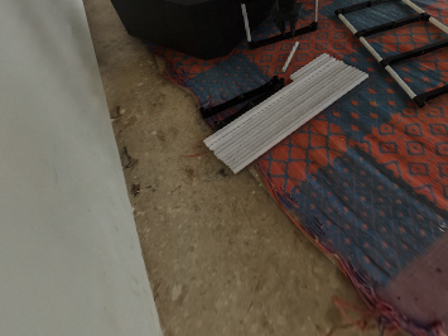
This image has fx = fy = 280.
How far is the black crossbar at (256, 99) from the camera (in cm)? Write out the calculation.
Physical size: about 29.9 cm
Edges: (214, 127), (285, 80)
Size in pixels = sqrt((285 - 214)^2 + (127 - 80)^2) = 85 px
Distance = focal length * physical size / size in pixels = 280 * 29.9 / 85 = 98.5 cm
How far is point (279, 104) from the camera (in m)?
0.934
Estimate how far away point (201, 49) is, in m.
1.064
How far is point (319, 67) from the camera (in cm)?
101.1
